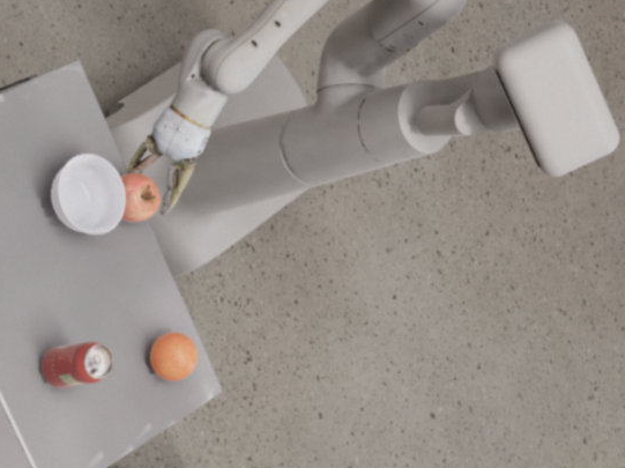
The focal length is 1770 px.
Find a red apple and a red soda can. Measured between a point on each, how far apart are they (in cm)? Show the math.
Red apple: pixel (144, 206), depth ~ 284.6 cm
Red soda can: pixel (87, 357), depth ~ 268.9 cm
Gap across the image ~ 25.9 cm
Depth gap = 284.6 - 268.9 = 15.7 cm
Total distance = sqrt(gap across the image**2 + depth gap**2) = sqrt(25.9**2 + 15.7**2) = 30.3 cm
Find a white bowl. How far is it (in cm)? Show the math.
Pixel: (97, 202)
Opposite edges: (88, 153), (88, 234)
Apparent span = 234 - 153 = 81 px
Actual span ~ 13.0 cm
Depth = focal length * actual span / apparent span = 1770 * 13.0 / 81 = 284.1 cm
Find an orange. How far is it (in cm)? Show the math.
Pixel: (170, 353)
Opposite edges: (173, 332), (173, 381)
Apparent span = 381 - 332 = 49 px
Actual span ~ 7.9 cm
Depth = focal length * actual span / apparent span = 1770 * 7.9 / 49 = 285.4 cm
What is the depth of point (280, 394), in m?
4.256
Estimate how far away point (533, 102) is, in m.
2.820
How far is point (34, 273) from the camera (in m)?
2.788
